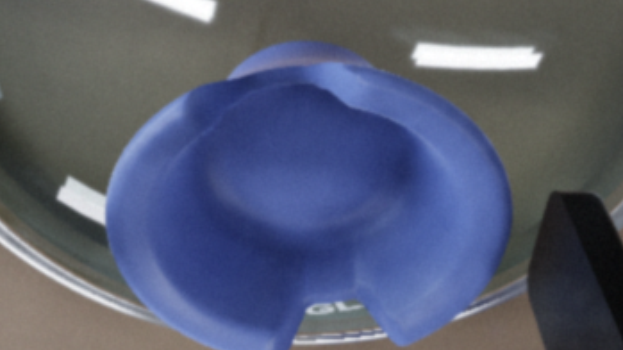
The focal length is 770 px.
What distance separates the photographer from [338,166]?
131 millimetres

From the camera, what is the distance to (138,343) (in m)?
0.225

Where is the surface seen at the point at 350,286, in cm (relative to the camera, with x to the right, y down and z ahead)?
(0.7, 1.9, 13.6)

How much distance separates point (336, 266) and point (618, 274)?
5.2 cm

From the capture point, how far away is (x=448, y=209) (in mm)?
120

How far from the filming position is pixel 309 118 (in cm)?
12.4

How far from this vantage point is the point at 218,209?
13.3cm

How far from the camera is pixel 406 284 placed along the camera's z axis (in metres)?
0.129

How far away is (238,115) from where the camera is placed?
12.3 centimetres

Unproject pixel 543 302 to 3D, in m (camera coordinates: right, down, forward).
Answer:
(0.034, 0.019, 0.116)

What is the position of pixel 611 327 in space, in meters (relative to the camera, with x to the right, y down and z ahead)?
(0.035, 0.018, 0.092)

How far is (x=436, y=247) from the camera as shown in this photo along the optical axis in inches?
4.91

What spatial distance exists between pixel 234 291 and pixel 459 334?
112 millimetres

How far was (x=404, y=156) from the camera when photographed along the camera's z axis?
128 millimetres
